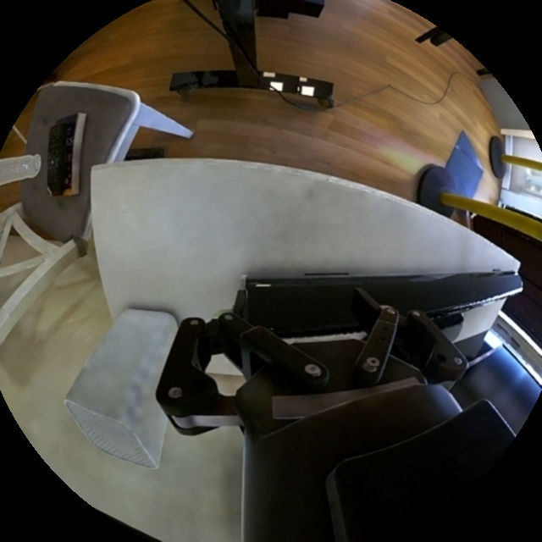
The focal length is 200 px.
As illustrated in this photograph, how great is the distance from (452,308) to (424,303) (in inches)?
2.97

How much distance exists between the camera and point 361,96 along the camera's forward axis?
0.62 meters

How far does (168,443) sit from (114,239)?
0.34 meters

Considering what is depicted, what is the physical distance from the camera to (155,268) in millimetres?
250

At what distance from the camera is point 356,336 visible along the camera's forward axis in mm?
339

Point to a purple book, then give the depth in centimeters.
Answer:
(71, 172), 25.3 centimeters

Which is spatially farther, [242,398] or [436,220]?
[436,220]

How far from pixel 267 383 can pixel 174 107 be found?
994 mm

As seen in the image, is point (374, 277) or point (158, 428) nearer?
point (158, 428)

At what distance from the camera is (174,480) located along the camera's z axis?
165mm

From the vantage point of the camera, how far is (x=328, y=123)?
0.69 metres

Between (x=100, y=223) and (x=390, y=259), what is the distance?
43.3 centimetres

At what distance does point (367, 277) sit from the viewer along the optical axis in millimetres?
247

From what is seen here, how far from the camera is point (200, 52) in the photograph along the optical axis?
48.1 cm

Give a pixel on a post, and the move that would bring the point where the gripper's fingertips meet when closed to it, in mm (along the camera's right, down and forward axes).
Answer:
[439,191], offset (883, -446, 608)

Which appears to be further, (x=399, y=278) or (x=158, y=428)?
(x=399, y=278)

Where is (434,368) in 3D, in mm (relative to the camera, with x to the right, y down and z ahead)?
(76, 45, 66)

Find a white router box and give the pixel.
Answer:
(118, 378)

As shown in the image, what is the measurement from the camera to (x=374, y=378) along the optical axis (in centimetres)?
6.2

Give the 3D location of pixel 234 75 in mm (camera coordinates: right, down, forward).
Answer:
(-131, -695, 481)

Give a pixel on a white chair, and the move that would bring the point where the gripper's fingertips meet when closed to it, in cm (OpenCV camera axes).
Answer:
[73,248], offset (-51.6, -7.5, 16.6)

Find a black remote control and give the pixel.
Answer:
(58, 184)
